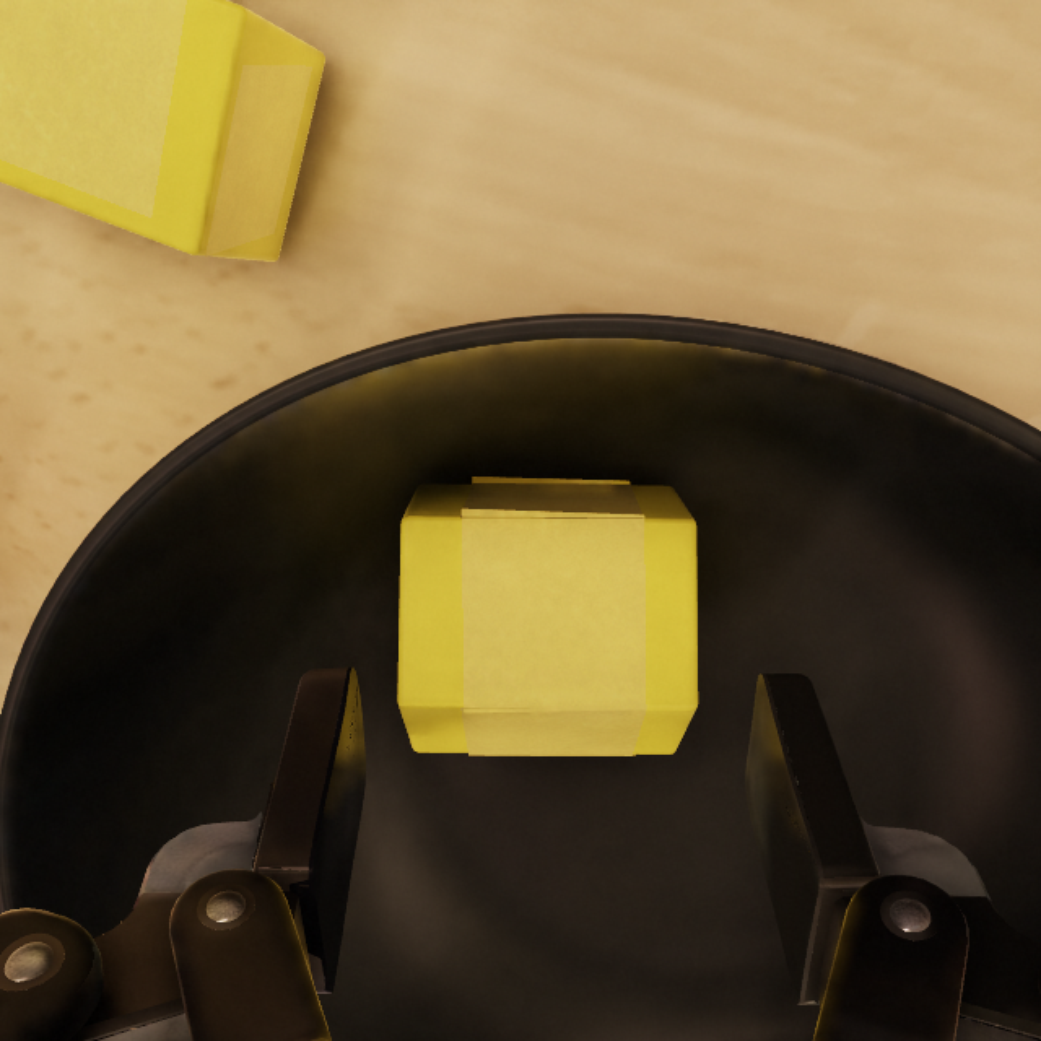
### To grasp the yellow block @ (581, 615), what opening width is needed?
3.9 cm.

